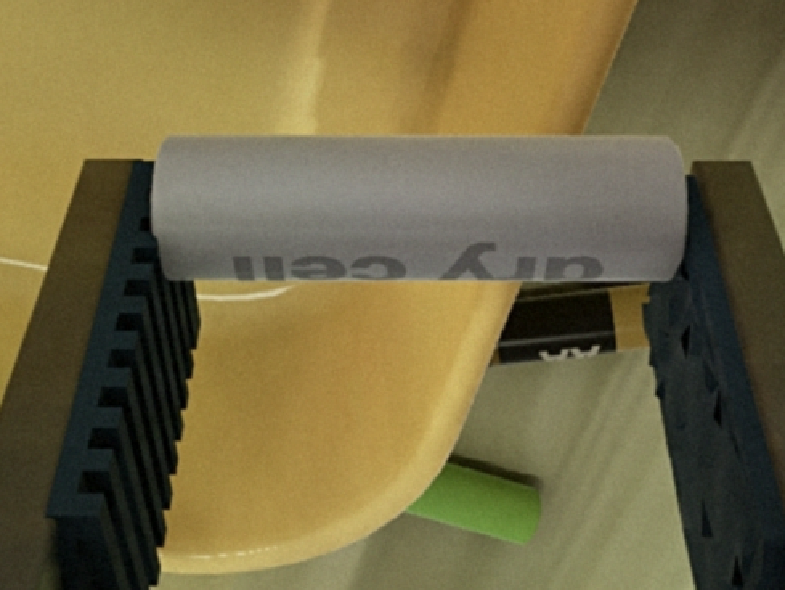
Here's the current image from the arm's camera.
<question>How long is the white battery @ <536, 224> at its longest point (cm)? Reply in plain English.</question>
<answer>The object referred to as the white battery @ <536, 224> is roughly 4.9 centimeters long.</answer>
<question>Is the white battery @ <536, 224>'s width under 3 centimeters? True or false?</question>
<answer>True</answer>
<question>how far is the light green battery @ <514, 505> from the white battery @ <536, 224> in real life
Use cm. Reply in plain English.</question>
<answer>A straight line from the white battery @ <536, 224> to the light green battery @ <514, 505> would be 20.6 centimeters long.</answer>
